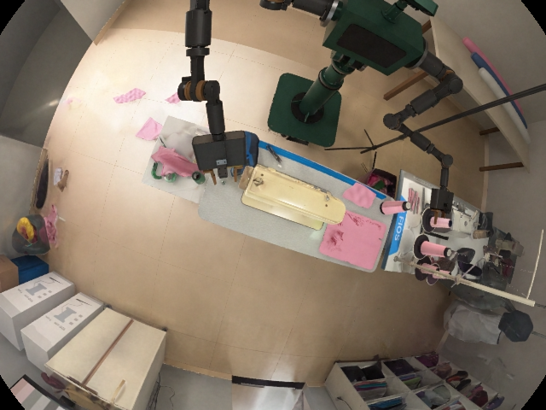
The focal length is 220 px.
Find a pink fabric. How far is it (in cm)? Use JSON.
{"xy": [355, 233], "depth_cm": 99.0}
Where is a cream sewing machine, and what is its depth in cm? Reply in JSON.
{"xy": [284, 190], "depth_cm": 71.6}
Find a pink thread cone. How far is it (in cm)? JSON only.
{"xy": [425, 246], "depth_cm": 83.1}
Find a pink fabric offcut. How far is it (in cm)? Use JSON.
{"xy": [362, 191], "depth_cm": 99.6}
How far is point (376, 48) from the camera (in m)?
0.607
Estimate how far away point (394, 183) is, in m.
1.313
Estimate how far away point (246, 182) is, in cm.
71.3
